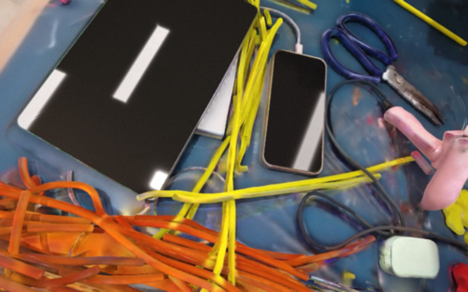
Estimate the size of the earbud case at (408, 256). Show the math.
True span ≈ 6.5 cm
Opposite edges: (379, 255), (439, 258)
Span in pixels = sqrt((439 - 379)^2 + (258 - 255)^2) = 60 px
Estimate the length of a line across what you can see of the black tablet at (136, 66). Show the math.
True span ≈ 16.1 cm
Opposite edges: (79, 34), (209, 107)
Span in pixels = sqrt((209 - 79)^2 + (107 - 34)^2) = 149 px
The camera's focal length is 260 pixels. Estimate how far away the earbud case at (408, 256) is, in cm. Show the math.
Depth = focal length * true span / span in pixels = 260 * 6.5 / 60 = 28.2 cm
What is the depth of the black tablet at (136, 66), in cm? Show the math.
Depth = focal length * true span / span in pixels = 260 * 16.1 / 149 = 28.1 cm
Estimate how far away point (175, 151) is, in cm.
26.6
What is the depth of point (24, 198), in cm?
20.4
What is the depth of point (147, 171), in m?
0.259
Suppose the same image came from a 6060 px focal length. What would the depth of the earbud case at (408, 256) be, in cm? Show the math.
Depth = focal length * true span / span in pixels = 6060 * 6.5 / 60 = 656.5 cm
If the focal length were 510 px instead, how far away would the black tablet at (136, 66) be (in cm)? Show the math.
Depth = focal length * true span / span in pixels = 510 * 16.1 / 149 = 55.1 cm
